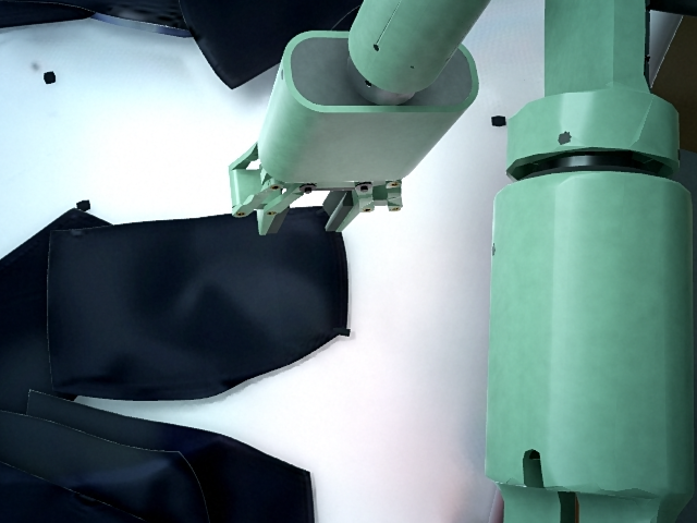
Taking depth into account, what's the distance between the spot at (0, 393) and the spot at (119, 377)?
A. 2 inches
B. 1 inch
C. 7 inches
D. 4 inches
D. 4 inches
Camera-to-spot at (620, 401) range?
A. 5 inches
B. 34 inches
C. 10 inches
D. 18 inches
C. 10 inches
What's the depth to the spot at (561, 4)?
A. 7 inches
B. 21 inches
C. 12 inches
C. 12 inches
